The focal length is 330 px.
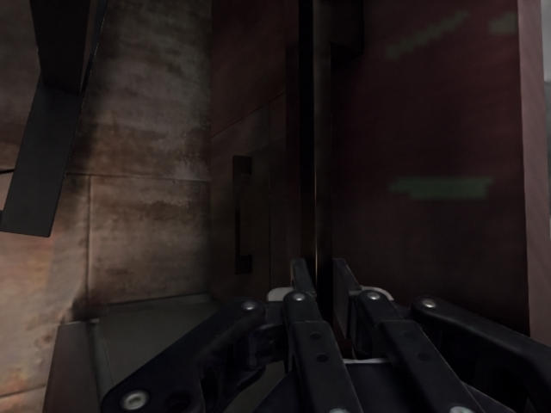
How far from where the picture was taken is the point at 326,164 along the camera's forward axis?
0.533ft

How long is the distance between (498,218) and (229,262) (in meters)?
0.633

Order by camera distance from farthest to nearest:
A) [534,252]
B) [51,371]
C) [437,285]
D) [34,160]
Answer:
[34,160] > [51,371] > [437,285] > [534,252]

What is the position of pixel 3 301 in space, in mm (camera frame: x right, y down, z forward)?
(-553, 194, 680)

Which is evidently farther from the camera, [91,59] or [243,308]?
[91,59]

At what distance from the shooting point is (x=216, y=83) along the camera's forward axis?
80.3cm

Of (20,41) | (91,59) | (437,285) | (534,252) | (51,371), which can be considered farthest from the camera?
(20,41)

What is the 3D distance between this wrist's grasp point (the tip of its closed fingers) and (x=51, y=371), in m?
0.469

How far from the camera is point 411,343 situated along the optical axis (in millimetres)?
90

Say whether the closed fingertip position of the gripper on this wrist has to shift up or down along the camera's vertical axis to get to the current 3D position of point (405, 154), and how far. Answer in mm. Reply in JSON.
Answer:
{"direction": "up", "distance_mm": 60}

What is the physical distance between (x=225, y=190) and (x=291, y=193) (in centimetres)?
51.8

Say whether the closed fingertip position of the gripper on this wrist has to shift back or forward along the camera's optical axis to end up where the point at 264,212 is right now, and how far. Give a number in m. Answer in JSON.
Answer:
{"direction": "forward", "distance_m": 0.418}

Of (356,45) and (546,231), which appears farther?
(356,45)

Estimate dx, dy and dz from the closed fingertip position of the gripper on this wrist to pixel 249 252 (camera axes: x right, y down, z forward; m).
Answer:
(-0.070, 0.052, 0.467)

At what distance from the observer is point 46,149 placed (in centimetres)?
61.5

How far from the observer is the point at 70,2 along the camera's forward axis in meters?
0.372

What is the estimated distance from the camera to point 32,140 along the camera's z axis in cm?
60.5

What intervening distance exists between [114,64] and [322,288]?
33.68 inches

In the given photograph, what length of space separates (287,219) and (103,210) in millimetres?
677

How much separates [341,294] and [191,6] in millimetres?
996

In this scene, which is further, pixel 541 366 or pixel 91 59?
pixel 91 59

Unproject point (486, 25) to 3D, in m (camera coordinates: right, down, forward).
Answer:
(0.080, -0.069, 0.126)

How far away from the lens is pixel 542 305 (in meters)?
0.118

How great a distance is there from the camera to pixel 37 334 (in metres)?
0.706

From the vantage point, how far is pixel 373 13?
17.5cm

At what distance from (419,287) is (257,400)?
29.6 cm

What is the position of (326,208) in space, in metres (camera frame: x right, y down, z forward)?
(0.025, 0.001, 0.161)
